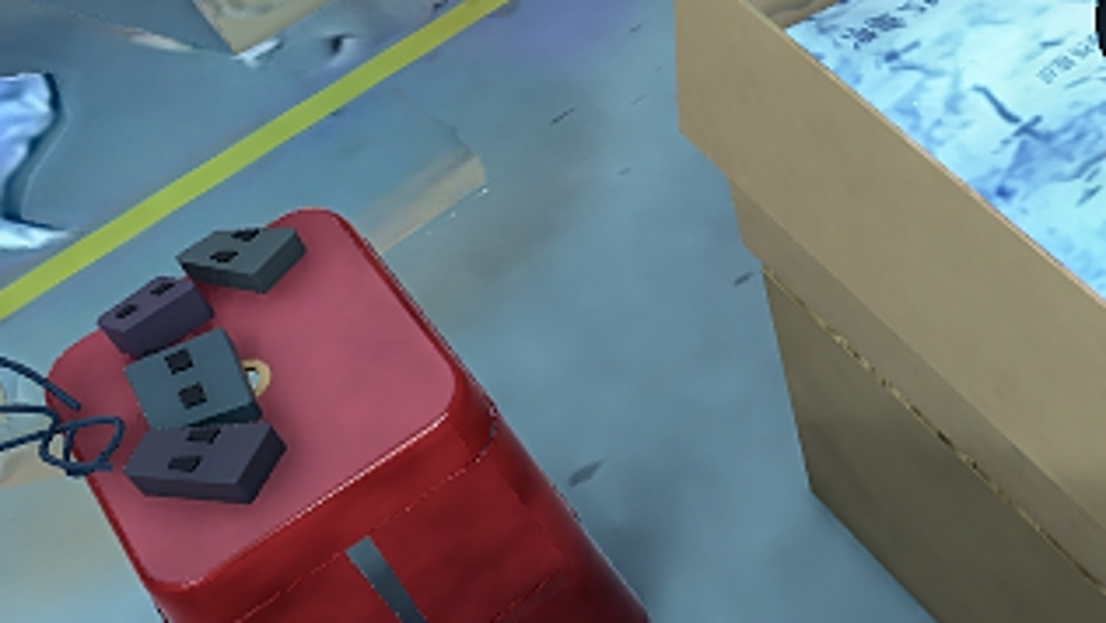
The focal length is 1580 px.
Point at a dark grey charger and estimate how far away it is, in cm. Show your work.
Pixel: (232, 250)
Edges: (178, 260), (296, 260)
Span in the image = 296 − 178 = 118 px
Actual span ≈ 9.7 cm
Distance = focal length × actual span ÷ span in the image = 1580 × 9.7 ÷ 118 = 129.9 cm
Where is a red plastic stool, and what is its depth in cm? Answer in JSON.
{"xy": [379, 407], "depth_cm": 125.3}
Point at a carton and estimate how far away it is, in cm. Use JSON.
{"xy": [852, 421], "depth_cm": 138.6}
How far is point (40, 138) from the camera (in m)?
2.127
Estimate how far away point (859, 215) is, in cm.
103.4
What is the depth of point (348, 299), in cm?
132.0
